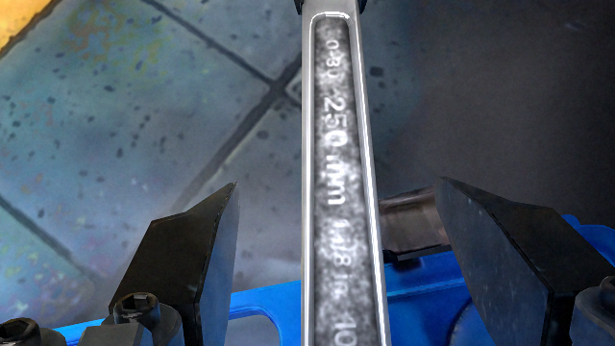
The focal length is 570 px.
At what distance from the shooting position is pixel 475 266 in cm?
10.7

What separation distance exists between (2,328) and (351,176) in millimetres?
124

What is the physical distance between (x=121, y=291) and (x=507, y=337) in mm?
60

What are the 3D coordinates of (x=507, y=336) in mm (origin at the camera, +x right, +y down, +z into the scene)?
(32, 26, 91)

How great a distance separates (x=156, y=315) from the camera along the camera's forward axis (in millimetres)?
68

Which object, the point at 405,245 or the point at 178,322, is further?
the point at 405,245

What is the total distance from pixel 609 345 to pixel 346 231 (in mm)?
108

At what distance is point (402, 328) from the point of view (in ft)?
0.872

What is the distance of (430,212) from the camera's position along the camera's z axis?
31.8cm

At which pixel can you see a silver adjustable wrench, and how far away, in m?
(345, 169), 0.178 m

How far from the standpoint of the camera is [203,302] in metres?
0.078

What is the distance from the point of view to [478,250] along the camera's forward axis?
0.105 m

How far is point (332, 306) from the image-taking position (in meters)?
0.165

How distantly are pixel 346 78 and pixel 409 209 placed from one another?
0.151 meters

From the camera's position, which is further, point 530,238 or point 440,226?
point 440,226

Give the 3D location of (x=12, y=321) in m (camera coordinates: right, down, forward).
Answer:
(-0.034, 0.017, 0.065)

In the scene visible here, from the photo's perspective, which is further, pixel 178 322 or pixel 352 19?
pixel 352 19

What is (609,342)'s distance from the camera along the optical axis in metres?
0.066
